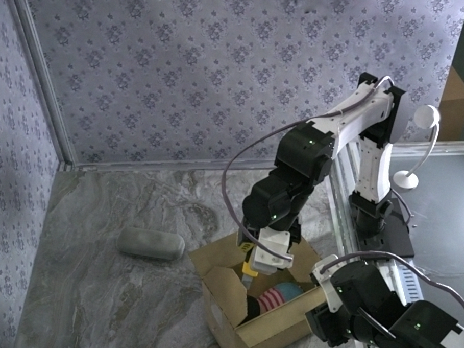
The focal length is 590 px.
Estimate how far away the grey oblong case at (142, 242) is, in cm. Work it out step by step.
Actual span ≈ 15.5 cm
Endpoints: (117, 238), (183, 249)
Apparent span = √((183 − 117)² + (249 − 238)²) = 67 px
Distance = focal length × actual span / apparent span = 590 × 15.5 / 67 = 136.5 cm
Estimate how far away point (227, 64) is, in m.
1.452
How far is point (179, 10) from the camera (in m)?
1.340
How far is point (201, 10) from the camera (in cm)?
134.4
